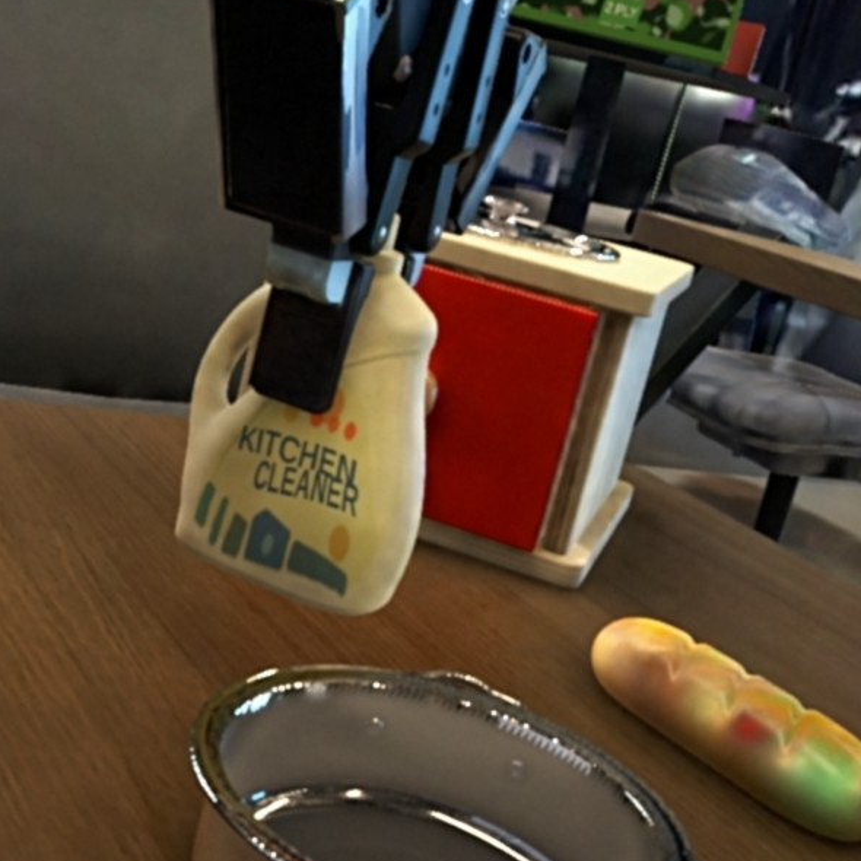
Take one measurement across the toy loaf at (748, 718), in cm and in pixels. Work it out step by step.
True span ≈ 2.8 cm
Edges: (715, 768), (771, 684)
Apparent span = √((771 - 715)² + (768 - 684)²) = 101 px
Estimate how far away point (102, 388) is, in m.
1.63
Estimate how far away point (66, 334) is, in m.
1.59
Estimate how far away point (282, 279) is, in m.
0.33
